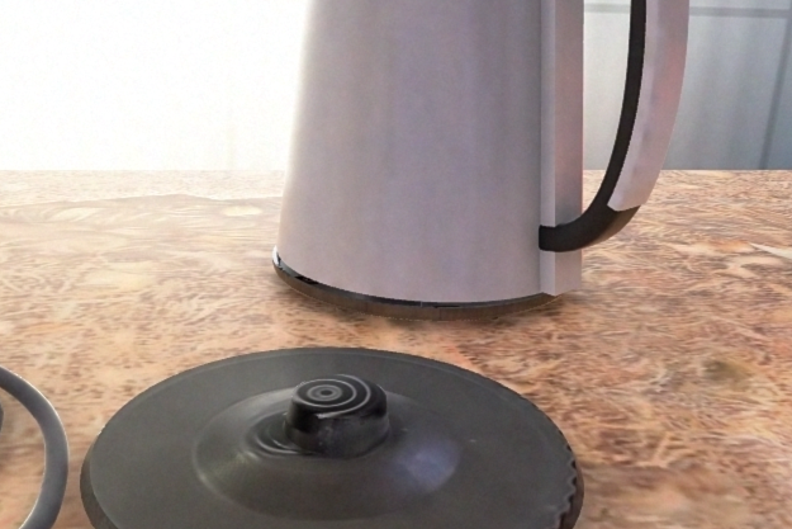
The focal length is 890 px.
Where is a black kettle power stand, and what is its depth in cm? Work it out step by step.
Location: (303, 449)
Opposite edges: (81, 492), (584, 492)
Span in pixels = 584 - 81 = 503 px
True span ≈ 14.6 cm
Depth = focal length × true span / span in pixels = 890 × 14.6 / 503 = 25.8 cm
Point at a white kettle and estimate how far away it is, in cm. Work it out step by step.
Location: (455, 62)
Opposite edges: (299, 43), (682, 87)
Span in pixels = √((682 - 299)² + (87 - 43)²) = 386 px
True span ≈ 17.2 cm
Depth = focal length × true span / span in pixels = 890 × 17.2 / 386 = 39.7 cm
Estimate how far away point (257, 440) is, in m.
0.277
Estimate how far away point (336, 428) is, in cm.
26.7
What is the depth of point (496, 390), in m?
0.327
